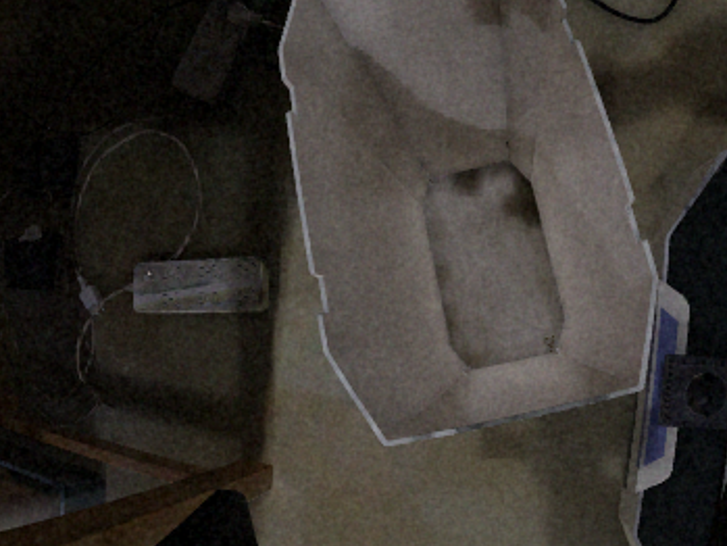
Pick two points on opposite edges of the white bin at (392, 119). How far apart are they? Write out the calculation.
Physical span ≈ 18.7 cm
Edge pixels: (300, 217), (616, 144)
Span in pixels = √((616 - 300)² + (217 - 144)²) = 324 px
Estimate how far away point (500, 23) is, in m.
0.507
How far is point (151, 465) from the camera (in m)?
0.660
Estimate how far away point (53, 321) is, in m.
0.844
